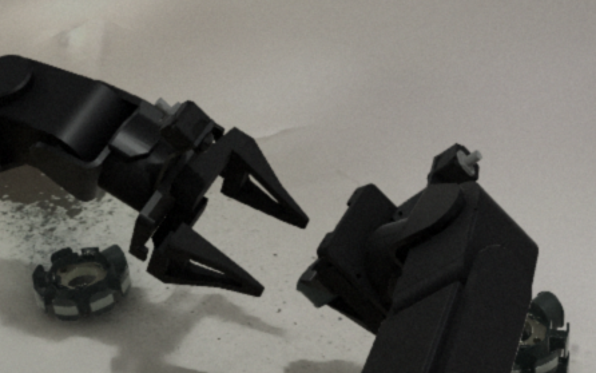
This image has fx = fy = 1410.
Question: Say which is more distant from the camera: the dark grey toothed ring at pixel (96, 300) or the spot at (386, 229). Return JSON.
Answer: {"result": "dark grey toothed ring at pixel (96, 300)"}

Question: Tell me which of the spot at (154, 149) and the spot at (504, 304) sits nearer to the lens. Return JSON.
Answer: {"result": "spot at (504, 304)"}

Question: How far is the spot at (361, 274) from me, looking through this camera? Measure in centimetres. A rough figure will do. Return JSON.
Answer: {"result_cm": 94}

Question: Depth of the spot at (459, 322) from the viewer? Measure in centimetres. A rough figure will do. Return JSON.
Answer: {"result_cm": 78}

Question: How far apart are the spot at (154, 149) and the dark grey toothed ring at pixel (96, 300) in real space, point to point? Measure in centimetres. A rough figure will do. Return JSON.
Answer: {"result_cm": 23}

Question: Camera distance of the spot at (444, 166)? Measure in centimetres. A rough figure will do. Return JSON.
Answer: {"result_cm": 99}

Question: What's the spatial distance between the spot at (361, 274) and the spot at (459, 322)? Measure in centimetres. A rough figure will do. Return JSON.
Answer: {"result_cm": 17}

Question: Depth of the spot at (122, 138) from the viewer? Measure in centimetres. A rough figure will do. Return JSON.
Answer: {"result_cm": 102}

